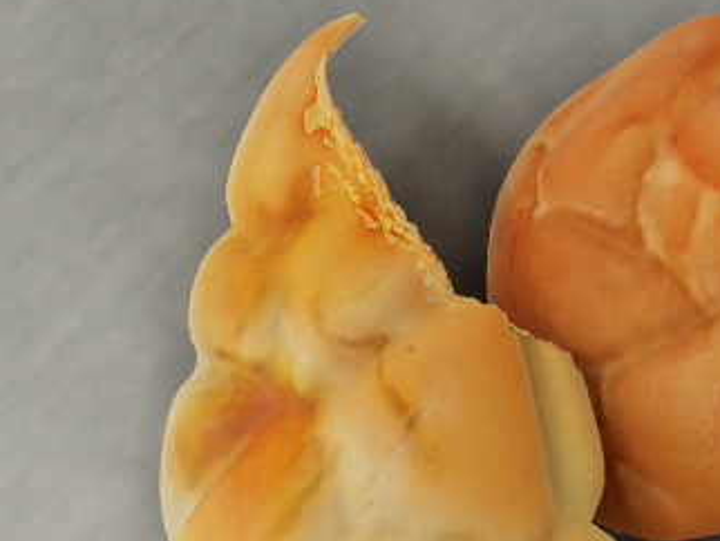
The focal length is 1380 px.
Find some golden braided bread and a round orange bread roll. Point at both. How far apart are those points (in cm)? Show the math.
Golden braided bread: pixel (349, 394), depth ≈ 19.8 cm
Round orange bread roll: pixel (718, 188), depth ≈ 20.1 cm
Gap in the image plane ≈ 6.2 cm
Depth gap = 20.1 - 19.8 = 0.3 cm
Straight-line distance = √(gap in the image plane² + depth gap²) = √(6.2² + 0.3²) = 6.2 cm
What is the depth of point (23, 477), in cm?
24.1
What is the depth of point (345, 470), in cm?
19.4
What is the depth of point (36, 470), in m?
0.24
